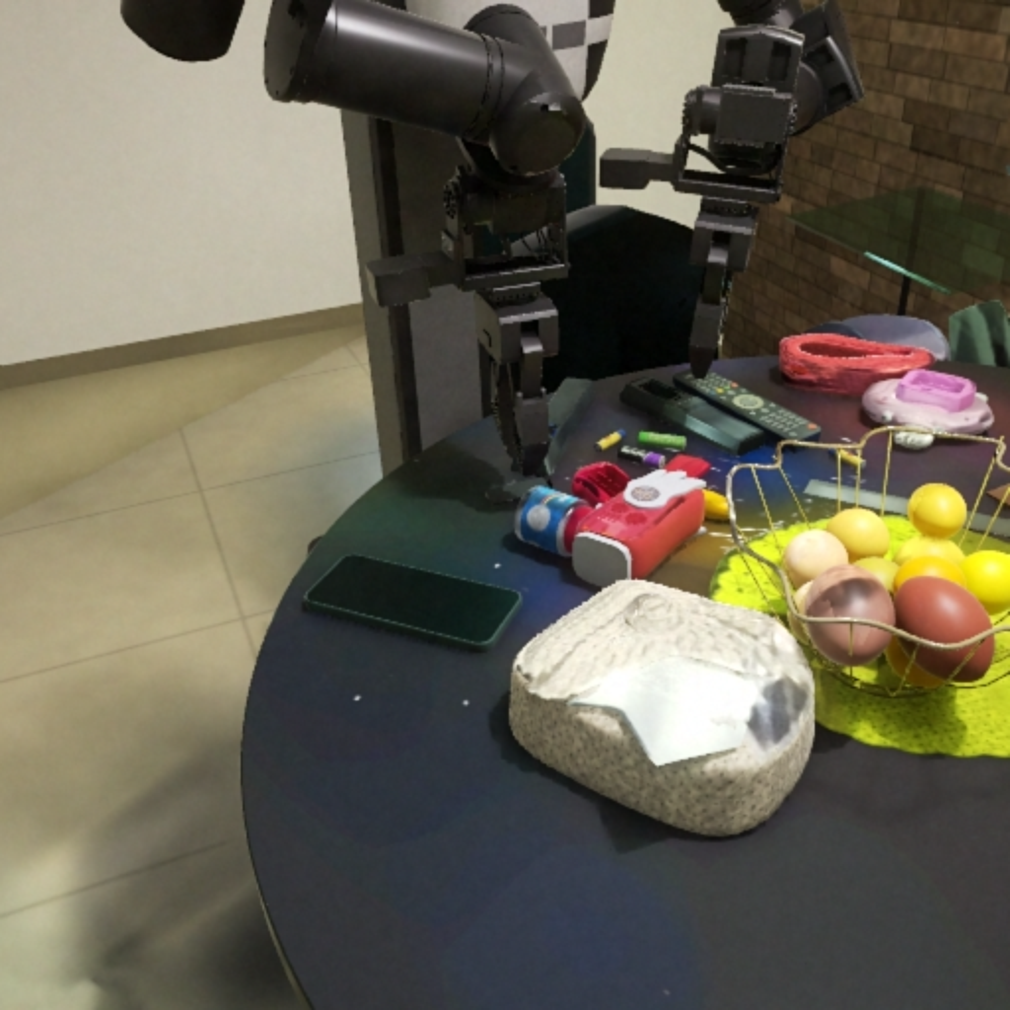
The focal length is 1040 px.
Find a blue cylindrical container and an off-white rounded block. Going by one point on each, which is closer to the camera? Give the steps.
Blue cylindrical container: pixel (547, 521), depth ≈ 91.9 cm
Off-white rounded block: pixel (687, 695), depth ≈ 68.8 cm
Compare the depths: 68.8 < 91.9
Closer: off-white rounded block
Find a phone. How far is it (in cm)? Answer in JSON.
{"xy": [415, 590], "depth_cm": 89.1}
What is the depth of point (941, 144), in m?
1.977
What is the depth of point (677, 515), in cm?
91.5
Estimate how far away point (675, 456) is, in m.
1.083
